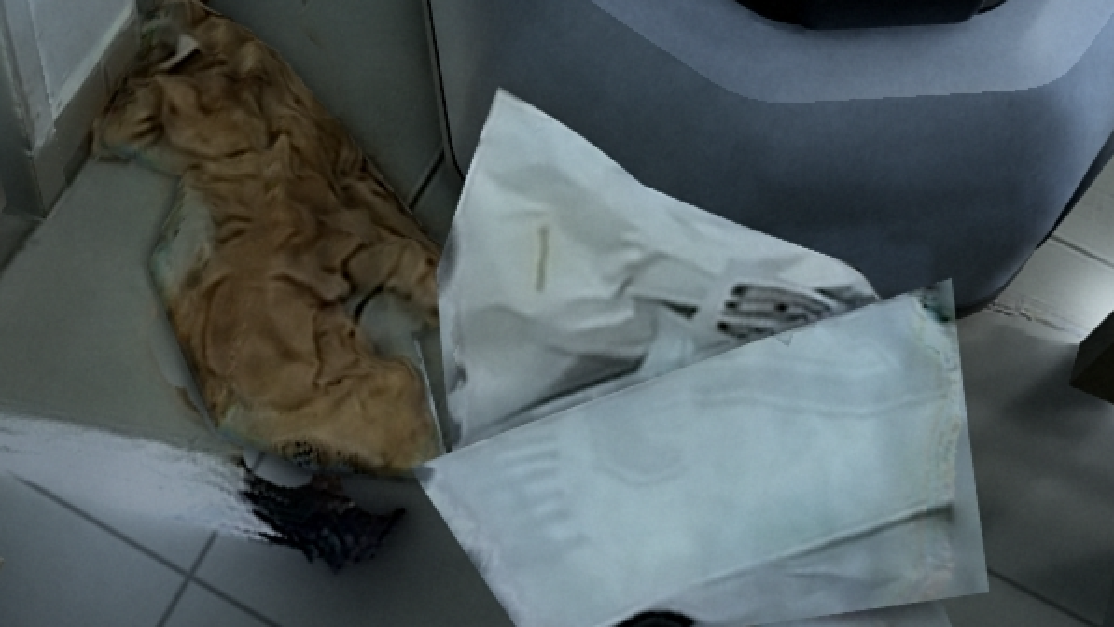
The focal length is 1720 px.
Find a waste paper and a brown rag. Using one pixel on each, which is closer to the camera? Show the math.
Waste paper: pixel (782, 478), depth: about 83.1 cm
Brown rag: pixel (269, 290), depth: about 131.0 cm
Comparison: 83.1 < 131.0
Answer: waste paper
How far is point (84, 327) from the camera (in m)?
1.337
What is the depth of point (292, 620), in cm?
123.3
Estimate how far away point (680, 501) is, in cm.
83.1
